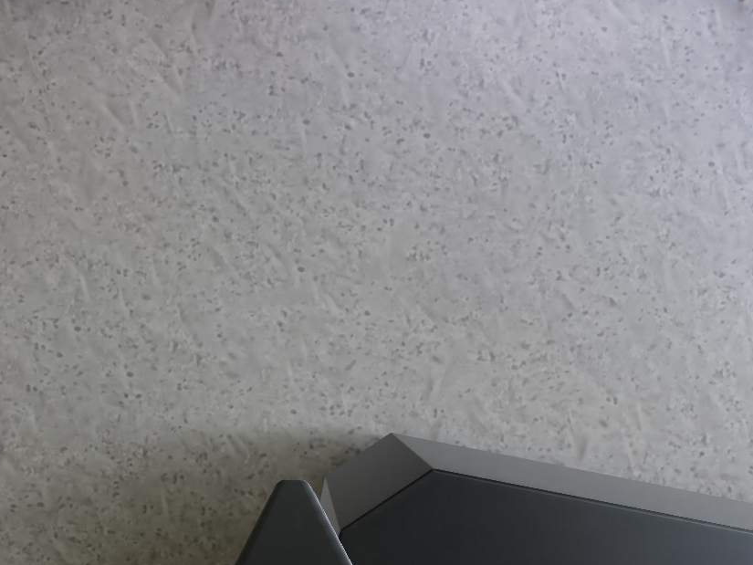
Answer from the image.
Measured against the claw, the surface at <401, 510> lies right.
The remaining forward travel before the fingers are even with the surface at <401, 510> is 28.7 cm.
